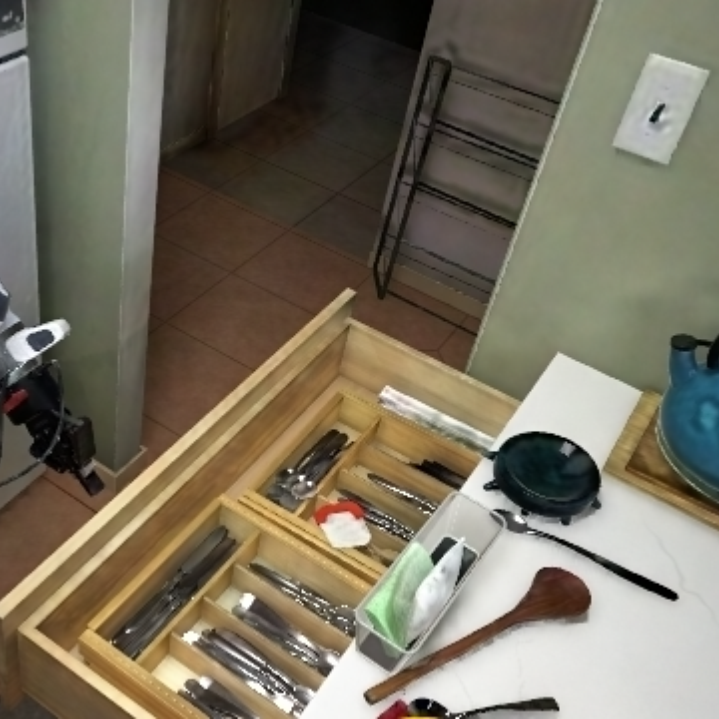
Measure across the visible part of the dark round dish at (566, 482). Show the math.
True size: about 13.2 cm
Opposite edges: (493, 478), (601, 478)
Size in the image = 601 - 493 = 108 px
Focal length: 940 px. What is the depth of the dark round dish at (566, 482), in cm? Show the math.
Distance = focal length * true size / size in the image = 940 * 13.2 / 108 = 114.9 cm
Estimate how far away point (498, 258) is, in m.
2.868
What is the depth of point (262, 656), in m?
1.162
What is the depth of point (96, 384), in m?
2.141
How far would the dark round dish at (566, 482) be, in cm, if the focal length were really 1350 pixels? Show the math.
Distance = focal length * true size / size in the image = 1350 * 13.2 / 108 = 165.0 cm
